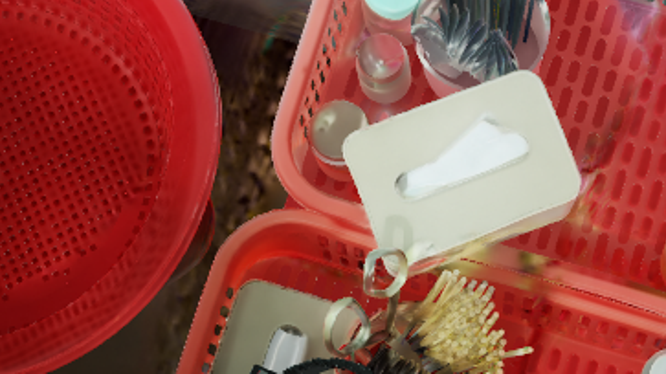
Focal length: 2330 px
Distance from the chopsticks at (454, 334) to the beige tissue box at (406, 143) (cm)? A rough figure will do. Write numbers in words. Eighteen centimetres
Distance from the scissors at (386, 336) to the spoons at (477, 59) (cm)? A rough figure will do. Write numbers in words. Twenty-four centimetres
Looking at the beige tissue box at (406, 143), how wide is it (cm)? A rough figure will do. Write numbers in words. Seventeen centimetres
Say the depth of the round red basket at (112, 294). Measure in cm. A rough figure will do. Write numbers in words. Two hundred five centimetres
